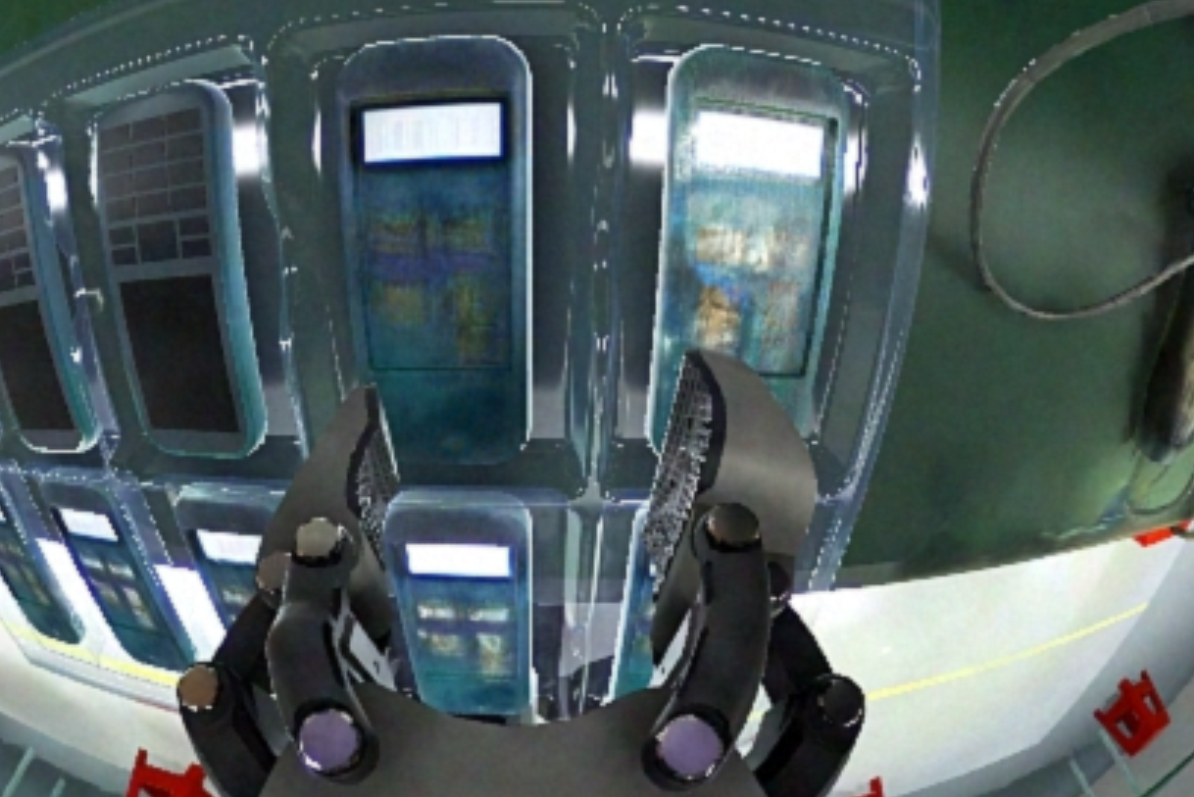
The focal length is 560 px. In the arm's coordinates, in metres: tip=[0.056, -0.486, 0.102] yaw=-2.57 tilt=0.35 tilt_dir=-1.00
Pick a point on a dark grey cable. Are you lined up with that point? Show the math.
Dark grey cable: at (1030, 83)
Spot straight below the gripper: (529, 339)
Gap right in the picture ≈ 0.112 m
Gap up in the picture ≈ 0.085 m
Picture right, in the arm's axes = (cos(yaw), sin(yaw)) = (cos(-2.57), sin(-2.57)) = (-0.841, -0.541)
Picture up, in the arm's axes = (-sin(yaw), cos(yaw)) = (0.541, -0.841)
Move = gap right × picture right + gap up × picture up = 0.112 × (-0.841, -0.541) + 0.085 × (0.541, -0.841) = (-0.048, -0.132) m
Goal = tip + move = (0.056, -0.486) + (-0.048, -0.132) = (0.008, -0.618) m
Distance to move = √((-0.048)² + (-0.132)²) = 0.140 m
Lined up (within 0.02 m)? 0.140 ≥ 0.02, so no
